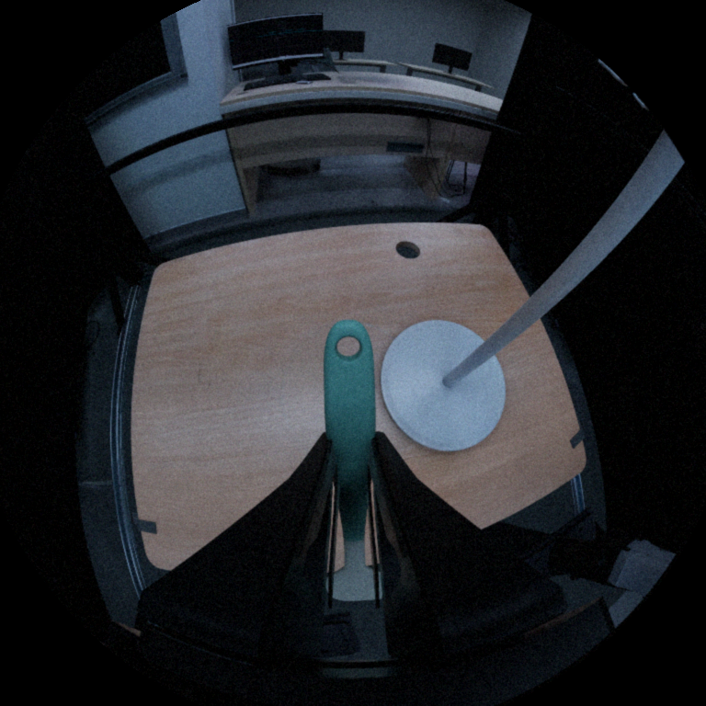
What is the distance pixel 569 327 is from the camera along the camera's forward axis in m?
1.081

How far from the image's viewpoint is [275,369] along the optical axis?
38.2 centimetres

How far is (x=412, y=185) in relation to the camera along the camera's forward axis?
1572 mm

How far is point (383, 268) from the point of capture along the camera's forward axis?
0.468 meters

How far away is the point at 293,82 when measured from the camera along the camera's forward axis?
0.798m

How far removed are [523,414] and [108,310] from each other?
6.223ft

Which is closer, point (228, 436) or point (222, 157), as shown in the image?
point (228, 436)

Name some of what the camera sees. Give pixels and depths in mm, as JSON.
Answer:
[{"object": "teal spatula", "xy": [352, 415], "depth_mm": 83}, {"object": "white hook stand", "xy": [428, 404], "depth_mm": 361}]

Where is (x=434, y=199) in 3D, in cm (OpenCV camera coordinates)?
(53.7, -100.9, 149.0)

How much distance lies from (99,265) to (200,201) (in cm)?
70.2

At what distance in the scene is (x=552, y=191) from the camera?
101.1 cm

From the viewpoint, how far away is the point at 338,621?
0.226m

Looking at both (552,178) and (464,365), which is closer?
(464,365)

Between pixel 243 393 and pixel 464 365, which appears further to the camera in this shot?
pixel 243 393

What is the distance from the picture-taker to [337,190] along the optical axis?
1.488 metres

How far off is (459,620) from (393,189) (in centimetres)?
190.0

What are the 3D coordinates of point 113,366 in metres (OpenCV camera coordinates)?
(-1.218, 0.068, 0.958)

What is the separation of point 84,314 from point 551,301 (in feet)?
6.393
